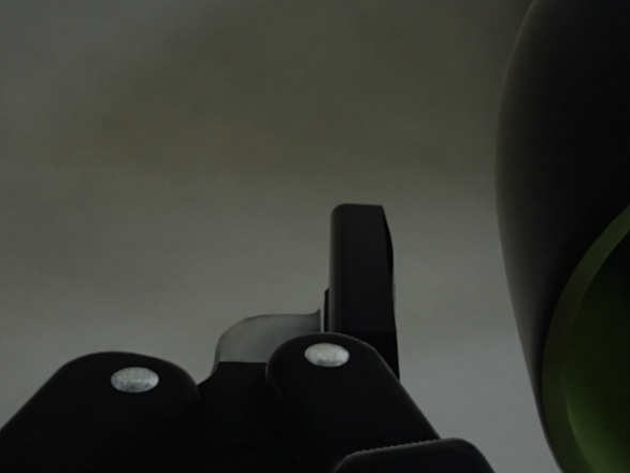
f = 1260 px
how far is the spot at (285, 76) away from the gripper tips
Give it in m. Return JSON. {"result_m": 0.12}
